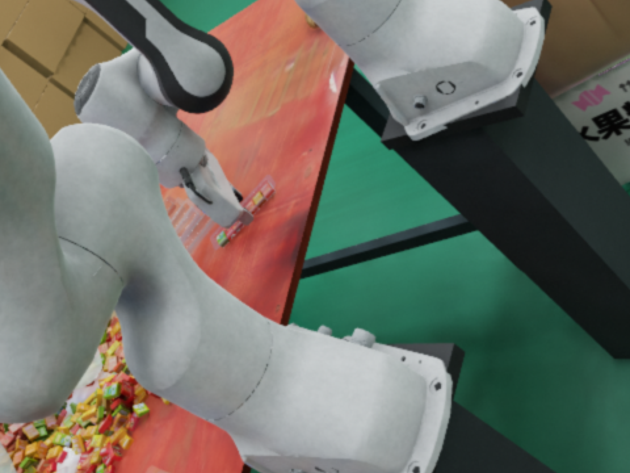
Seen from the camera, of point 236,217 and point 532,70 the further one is point 236,217.
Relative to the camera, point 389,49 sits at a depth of 0.89 metres.
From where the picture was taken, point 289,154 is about 1.18 metres away.
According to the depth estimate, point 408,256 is 1.93 metres from the camera.
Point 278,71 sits 1.37 metres from the camera.
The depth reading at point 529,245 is 1.14 metres.
